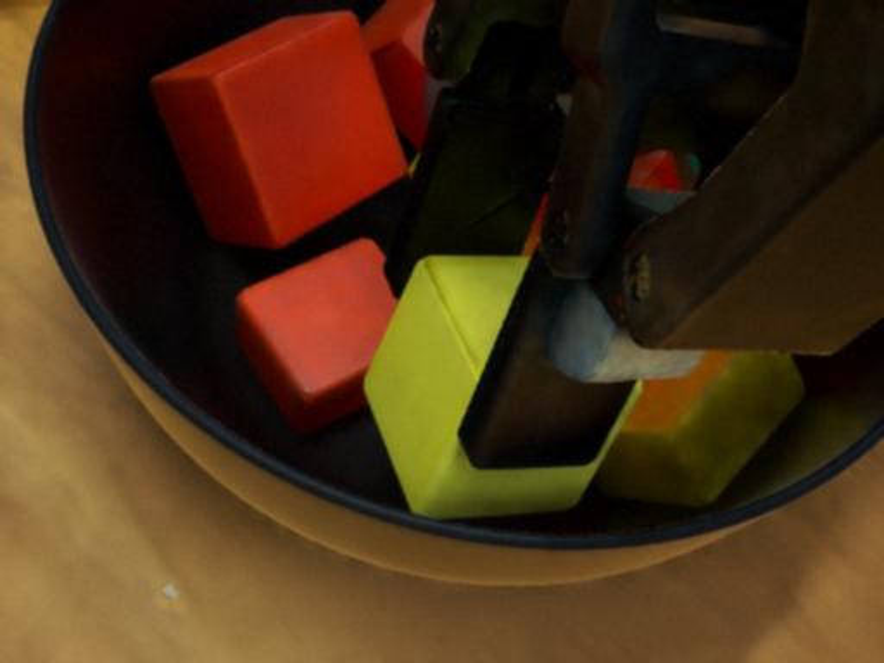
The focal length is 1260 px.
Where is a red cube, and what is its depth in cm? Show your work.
Position in the image: (315, 142)
Endpoints: (183, 172), (381, 93)
Span in the image = √((381 − 183)² + (172 − 93)²) = 213 px
Actual span ≈ 4.5 cm
Distance from the camera = focal length × actual span / span in the image = 1260 × 4.5 / 213 = 26.6 cm
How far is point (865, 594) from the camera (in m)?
0.261
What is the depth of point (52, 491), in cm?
24.6
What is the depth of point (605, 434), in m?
0.189
